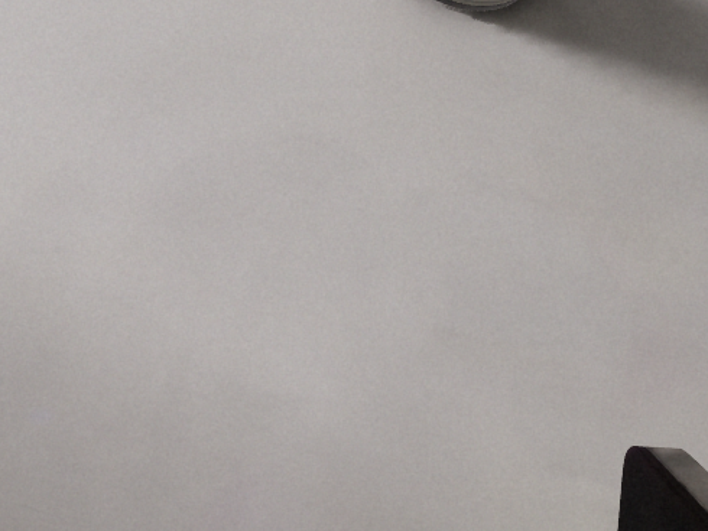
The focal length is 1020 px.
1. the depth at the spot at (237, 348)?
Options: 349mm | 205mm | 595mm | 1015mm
349mm
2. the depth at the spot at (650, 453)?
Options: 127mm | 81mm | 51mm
127mm
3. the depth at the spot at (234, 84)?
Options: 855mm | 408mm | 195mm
408mm
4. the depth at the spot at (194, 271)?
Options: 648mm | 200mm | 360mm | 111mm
360mm
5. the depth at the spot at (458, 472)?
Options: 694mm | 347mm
347mm
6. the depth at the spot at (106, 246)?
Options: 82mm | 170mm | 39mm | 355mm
355mm
